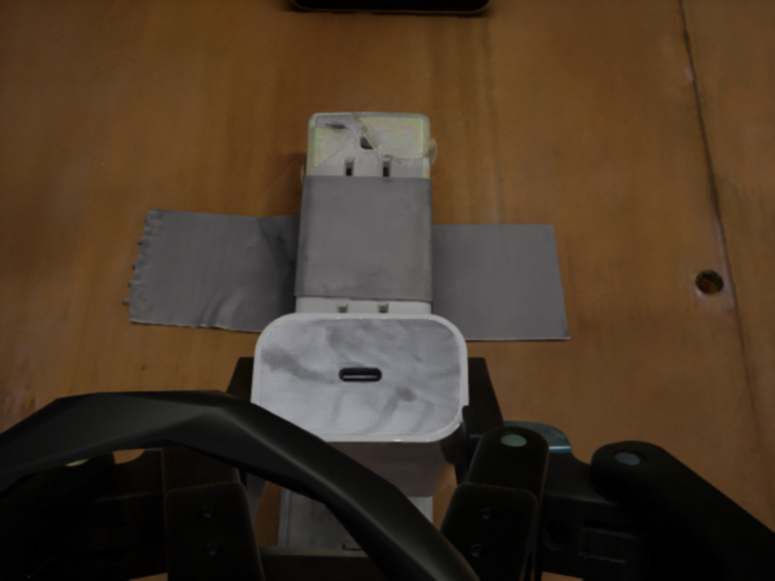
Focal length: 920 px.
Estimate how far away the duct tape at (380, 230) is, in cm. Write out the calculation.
Real span: about 14.9 cm
Edges: (140, 247), (558, 263)
Apparent span = sqrt((558 - 140)^2 + (263 - 247)^2) = 418 px
Depth = focal length * real span / apparent span = 920 * 14.9 / 418 = 32.8 cm
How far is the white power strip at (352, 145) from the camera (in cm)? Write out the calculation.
Real span: about 4.5 cm
Edges: (307, 148), (435, 142)
Apparent span = sqrt((435 - 307)^2 + (148 - 142)^2) = 128 px
Depth = focal length * real span / apparent span = 920 * 4.5 / 128 = 32.3 cm
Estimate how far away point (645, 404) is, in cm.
30.1
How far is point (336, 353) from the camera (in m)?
0.182
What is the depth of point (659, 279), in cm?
32.5
